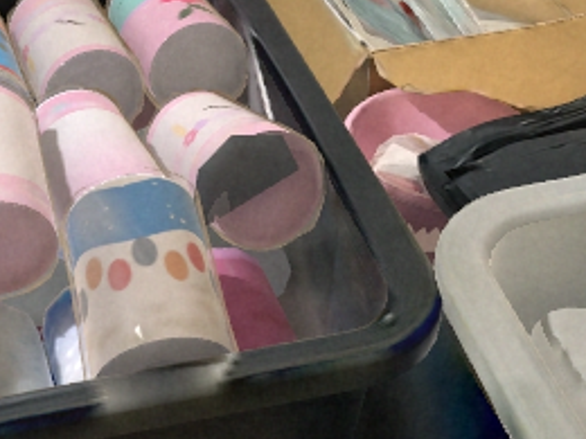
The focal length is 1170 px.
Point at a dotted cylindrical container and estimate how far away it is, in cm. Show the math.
Position in the image: (172, 309)
Opposite edges: (70, 282), (213, 258)
Span in the image = sqrt((213 - 70)^2 + (282 - 258)^2) = 145 px
True span ≈ 7.2 cm
Distance = focal length * true span / span in the image = 1170 * 7.2 / 145 = 58.1 cm
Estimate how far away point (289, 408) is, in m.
0.589
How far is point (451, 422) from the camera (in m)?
0.640
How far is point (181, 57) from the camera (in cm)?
75.7
